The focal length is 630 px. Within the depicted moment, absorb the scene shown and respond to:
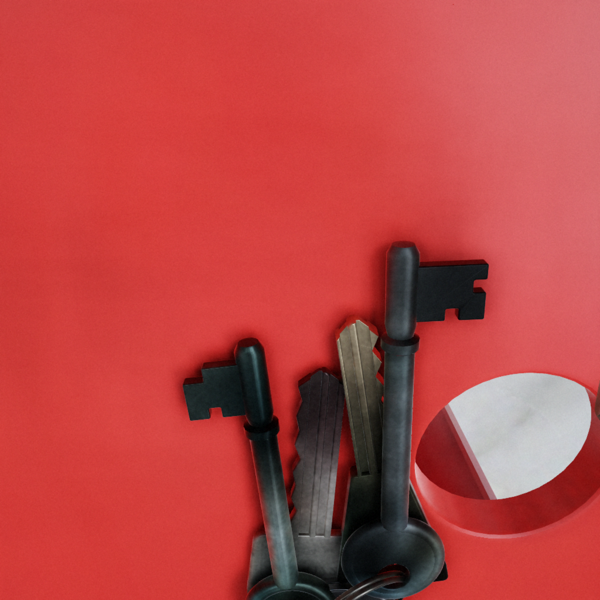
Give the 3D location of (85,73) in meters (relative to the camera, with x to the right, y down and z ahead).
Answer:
(-0.029, -0.031, 0.085)

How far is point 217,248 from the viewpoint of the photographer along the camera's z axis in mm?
96

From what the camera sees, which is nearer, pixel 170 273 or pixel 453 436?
pixel 170 273

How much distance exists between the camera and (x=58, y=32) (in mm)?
83

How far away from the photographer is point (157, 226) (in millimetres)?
94

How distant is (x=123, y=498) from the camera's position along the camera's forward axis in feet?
0.38

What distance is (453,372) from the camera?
0.11 m

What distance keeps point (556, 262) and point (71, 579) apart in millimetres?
108

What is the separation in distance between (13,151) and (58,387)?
1.54 inches

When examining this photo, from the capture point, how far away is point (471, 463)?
360 mm

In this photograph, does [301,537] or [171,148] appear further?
[301,537]

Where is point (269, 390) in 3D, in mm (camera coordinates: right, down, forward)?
(-5, 15, 103)

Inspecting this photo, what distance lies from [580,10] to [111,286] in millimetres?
77

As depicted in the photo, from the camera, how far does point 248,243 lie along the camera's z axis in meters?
0.10

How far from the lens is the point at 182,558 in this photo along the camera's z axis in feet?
0.40

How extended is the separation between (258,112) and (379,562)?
0.265ft

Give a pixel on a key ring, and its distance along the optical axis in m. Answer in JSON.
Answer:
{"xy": [375, 499], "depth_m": 0.112}

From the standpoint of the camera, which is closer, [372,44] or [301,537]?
[372,44]
